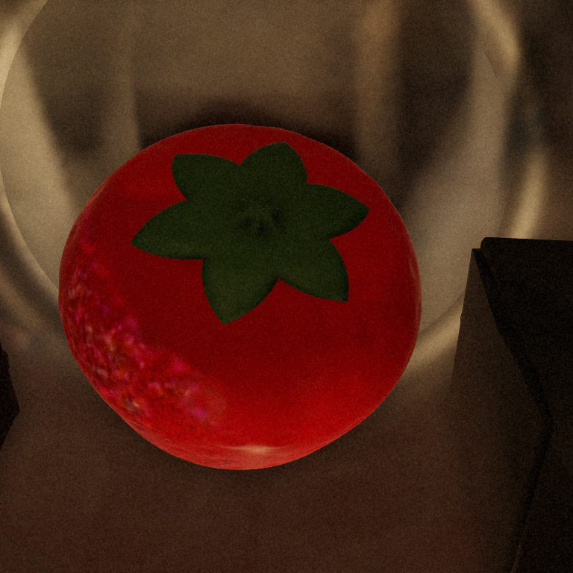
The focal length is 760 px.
Input: In gripper-forward terms, how far away is point x=168, y=6 from the tips? Use inches. Digits only.
Output: 1.0
Input: Relative to my fingertips, how far to the side is point x=172, y=52? Use inches. Digits only. Positive means right.
Output: -0.4
Input: What is the remaining forward travel for the fingers to reach point x=172, y=52? Use inches. Digits only.
Output: 1.0
Input: How far apart sideways are the gripper tips and point x=168, y=6, and in what direction? Use inches. Digits only. Positive means right.
Output: -0.4
